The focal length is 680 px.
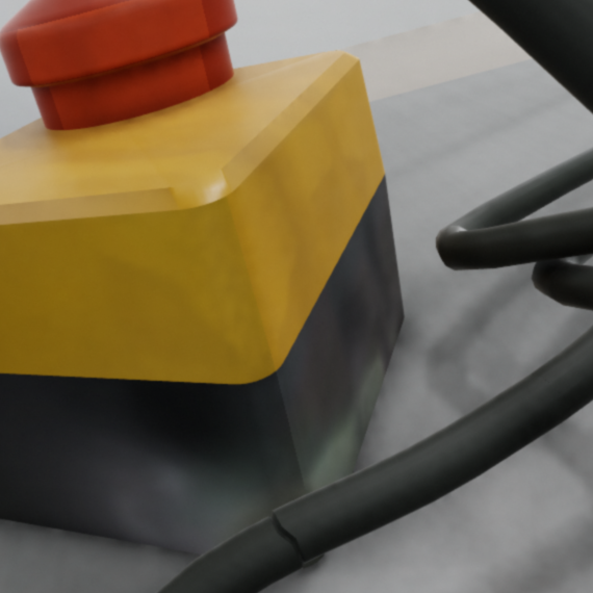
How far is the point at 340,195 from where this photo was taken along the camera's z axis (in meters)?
0.113

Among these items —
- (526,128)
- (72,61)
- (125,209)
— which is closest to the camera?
(125,209)

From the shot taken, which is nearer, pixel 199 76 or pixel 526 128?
pixel 199 76

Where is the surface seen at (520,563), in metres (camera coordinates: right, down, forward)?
(0.030, 0.036, 0.096)

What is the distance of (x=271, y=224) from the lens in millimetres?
86

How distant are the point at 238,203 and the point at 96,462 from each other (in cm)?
4.9

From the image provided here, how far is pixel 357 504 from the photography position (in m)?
0.077

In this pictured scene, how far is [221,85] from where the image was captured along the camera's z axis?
125 mm

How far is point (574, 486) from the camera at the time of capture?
0.107 meters

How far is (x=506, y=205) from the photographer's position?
0.488 ft

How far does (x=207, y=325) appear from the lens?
0.081 metres

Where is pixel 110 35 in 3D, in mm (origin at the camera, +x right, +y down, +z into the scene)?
(-30, -42, 108)

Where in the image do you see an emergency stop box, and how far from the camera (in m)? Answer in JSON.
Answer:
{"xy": [170, 330], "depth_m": 0.084}

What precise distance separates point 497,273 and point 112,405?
0.105 m

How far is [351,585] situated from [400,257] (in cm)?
10.2

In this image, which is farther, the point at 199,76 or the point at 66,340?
the point at 199,76

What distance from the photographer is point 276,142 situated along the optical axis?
9.0 cm

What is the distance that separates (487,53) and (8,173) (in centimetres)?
33.8
